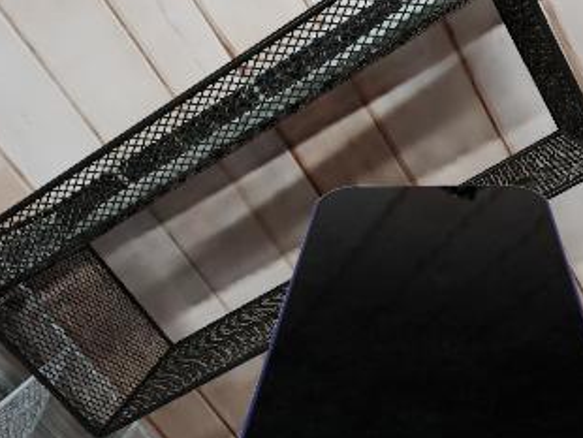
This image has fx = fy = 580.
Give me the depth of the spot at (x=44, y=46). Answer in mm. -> about 464 millimeters
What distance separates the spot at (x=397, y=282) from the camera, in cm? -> about 14.1 centimeters
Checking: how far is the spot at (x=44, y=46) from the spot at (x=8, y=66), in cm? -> about 3.1 centimeters
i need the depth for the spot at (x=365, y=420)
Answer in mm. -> about 107 millimeters
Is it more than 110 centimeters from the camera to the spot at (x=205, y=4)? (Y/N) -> N
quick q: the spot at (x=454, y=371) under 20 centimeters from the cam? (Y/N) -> Y
